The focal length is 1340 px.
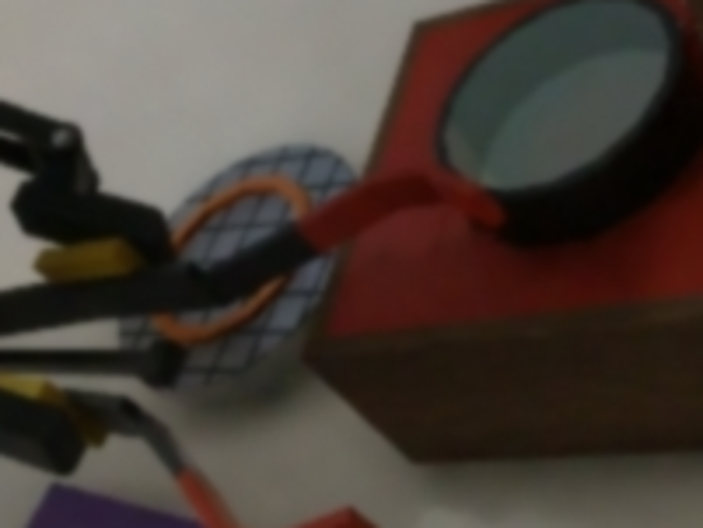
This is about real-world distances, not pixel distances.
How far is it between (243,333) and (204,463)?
0.035 metres

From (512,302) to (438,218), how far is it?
34 mm

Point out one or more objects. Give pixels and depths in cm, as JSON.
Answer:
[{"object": "round glass disc", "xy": [596, 152], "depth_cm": 24.5}]

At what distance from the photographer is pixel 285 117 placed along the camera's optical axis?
0.427 metres

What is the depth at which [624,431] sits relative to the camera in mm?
266

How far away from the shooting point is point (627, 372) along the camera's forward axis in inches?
9.71

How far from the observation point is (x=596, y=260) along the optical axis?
247 mm

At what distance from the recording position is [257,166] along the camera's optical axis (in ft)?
1.297

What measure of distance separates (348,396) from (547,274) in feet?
0.189

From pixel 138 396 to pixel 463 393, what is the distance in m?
0.141

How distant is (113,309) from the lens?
0.936ft

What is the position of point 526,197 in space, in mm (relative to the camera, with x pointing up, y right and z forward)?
(12, 32, 248)

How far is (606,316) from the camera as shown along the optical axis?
0.237 metres

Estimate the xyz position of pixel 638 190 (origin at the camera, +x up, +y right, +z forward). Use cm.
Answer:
(1.4, 5.3, 24.7)

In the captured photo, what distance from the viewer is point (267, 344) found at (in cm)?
34.3
